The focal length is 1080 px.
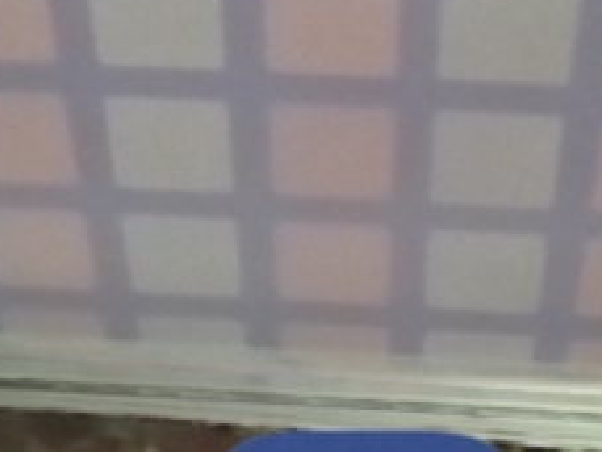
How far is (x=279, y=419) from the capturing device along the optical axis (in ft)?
1.727

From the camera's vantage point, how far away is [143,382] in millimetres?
548

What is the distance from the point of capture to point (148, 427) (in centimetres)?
50.1

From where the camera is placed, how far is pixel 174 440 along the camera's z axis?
494 mm

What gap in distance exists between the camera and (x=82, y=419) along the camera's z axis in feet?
1.659

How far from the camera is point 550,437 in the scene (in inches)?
20.15

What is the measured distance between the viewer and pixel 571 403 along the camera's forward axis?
527 millimetres

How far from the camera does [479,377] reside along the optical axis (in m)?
0.569
